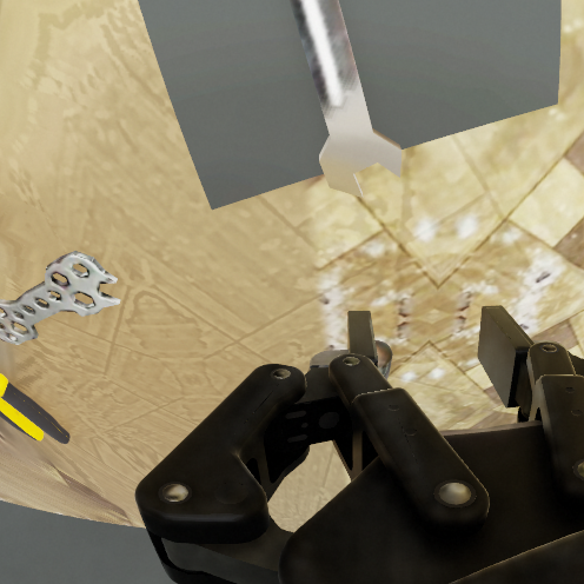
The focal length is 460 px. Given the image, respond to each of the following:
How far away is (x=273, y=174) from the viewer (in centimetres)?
19.7

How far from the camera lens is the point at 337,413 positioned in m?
0.122

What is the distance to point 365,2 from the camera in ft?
0.452

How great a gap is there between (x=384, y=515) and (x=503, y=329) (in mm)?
88

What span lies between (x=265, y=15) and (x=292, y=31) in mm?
12

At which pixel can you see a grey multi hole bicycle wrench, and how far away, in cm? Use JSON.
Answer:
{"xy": [50, 309], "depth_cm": 27.8}

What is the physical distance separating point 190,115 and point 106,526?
3.163 feet

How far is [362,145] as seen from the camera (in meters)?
0.179

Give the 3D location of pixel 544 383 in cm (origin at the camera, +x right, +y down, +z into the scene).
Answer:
(5.8, 2.3, 9.6)

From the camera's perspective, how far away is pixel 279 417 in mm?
118

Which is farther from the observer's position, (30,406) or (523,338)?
(30,406)

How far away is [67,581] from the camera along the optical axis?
77.8 centimetres

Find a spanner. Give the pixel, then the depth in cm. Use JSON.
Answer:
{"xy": [351, 113], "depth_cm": 16.8}

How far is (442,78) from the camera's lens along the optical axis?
0.159 meters

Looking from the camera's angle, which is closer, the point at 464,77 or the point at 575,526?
the point at 575,526

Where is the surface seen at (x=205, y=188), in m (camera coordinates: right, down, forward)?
(-0.040, -0.046, 0.204)

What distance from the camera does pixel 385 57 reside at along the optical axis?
0.504 ft

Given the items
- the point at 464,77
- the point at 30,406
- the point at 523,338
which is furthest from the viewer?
the point at 30,406
